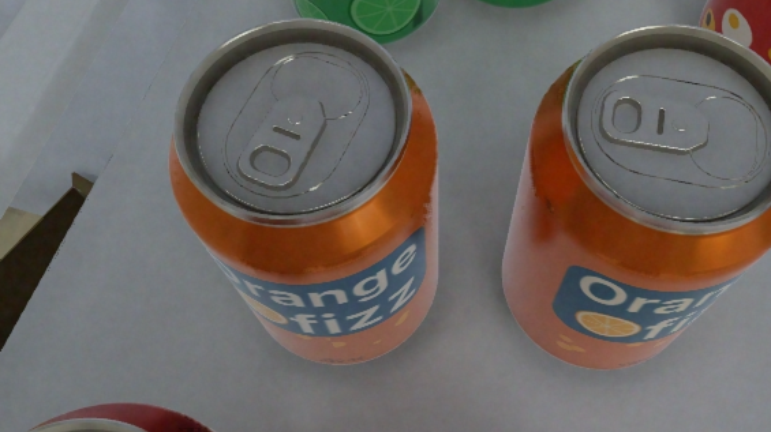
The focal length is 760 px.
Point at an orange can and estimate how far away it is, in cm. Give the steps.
Location: (642, 202)
Opposite edges: (545, 91), (729, 286)
Size in the image = √((729 - 545)² + (286 - 91)²) = 268 px
Physical size ≈ 6.3 cm
Distance = focal length · physical size / size in the image = 760 · 6.3 / 268 = 17.9 cm
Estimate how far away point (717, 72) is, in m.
0.182
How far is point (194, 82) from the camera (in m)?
0.177
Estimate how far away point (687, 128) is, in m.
0.173
